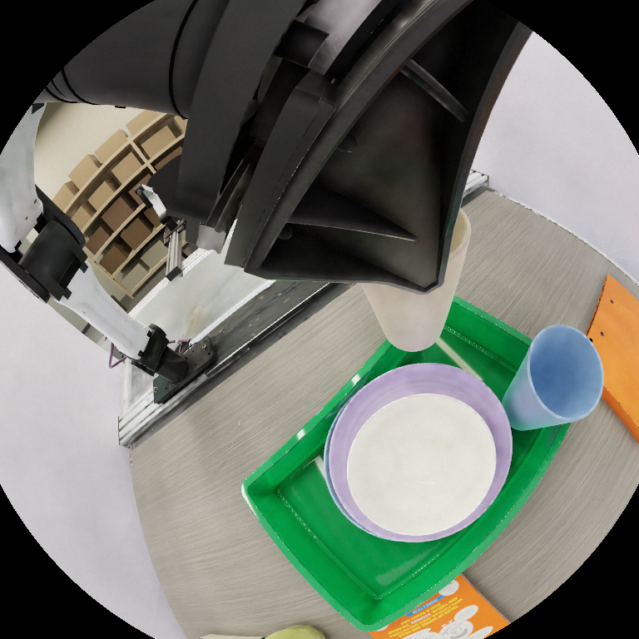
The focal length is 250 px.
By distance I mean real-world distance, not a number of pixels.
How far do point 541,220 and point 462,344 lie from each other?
0.380 m

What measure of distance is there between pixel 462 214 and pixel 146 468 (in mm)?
667

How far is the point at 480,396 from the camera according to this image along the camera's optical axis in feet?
0.731

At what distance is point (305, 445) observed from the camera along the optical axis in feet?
0.898

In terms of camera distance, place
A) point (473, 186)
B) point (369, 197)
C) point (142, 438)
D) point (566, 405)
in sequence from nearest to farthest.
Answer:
point (369, 197) < point (566, 405) < point (142, 438) < point (473, 186)

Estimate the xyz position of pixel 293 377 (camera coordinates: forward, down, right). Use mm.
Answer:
(388, 93, -42)

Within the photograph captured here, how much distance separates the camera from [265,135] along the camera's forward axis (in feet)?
0.199

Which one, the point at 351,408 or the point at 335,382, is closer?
the point at 351,408

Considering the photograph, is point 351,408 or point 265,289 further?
point 265,289

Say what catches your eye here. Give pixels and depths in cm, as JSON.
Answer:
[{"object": "white bowl", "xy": [437, 472], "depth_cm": 19.0}, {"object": "blue cup", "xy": [567, 396], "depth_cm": 15.5}]

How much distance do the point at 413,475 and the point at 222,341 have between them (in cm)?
43.3

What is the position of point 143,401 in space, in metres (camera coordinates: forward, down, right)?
(0.499, 0.210, -0.451)

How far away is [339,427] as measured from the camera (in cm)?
26.1

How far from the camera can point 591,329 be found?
204 millimetres

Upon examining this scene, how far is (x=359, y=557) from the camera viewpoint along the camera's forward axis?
0.199 m

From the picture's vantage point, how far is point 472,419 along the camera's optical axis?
16.8 centimetres

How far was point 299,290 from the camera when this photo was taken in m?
0.489

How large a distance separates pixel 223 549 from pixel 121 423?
1.557 ft
